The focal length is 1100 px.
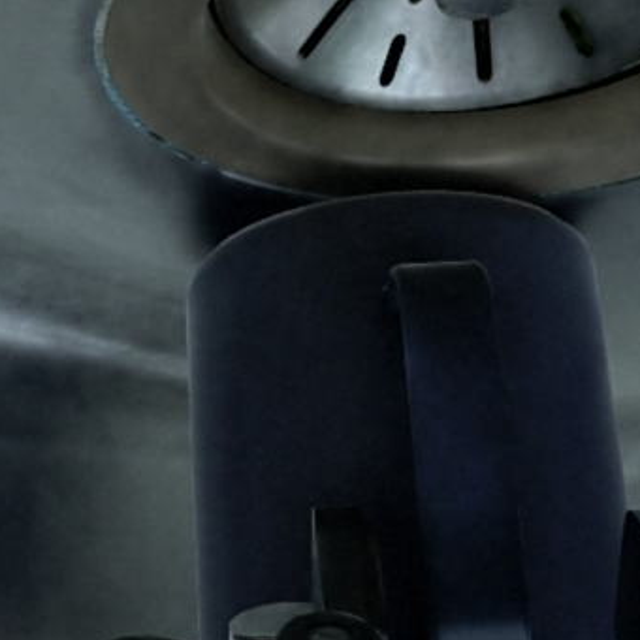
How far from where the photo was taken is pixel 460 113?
215 mm

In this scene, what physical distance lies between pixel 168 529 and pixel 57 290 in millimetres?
76

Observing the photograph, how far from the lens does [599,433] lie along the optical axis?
21.0cm

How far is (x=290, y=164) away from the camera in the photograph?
0.209 metres

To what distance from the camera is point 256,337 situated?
20.8cm

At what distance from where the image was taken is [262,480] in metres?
0.200

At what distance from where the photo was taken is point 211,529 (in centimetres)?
21.1

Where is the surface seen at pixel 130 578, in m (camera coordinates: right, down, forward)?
(-0.047, 0.064, 0.268)

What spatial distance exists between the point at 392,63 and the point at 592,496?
0.287 ft

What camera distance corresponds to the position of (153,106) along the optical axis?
0.598ft

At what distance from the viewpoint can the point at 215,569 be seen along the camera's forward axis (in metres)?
0.208

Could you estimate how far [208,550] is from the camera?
0.694 feet

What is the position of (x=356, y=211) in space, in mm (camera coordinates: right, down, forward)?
(7, -20, 206)

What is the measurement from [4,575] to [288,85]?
0.400ft

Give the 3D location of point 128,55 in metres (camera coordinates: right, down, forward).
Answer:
(-0.029, -0.040, 0.165)
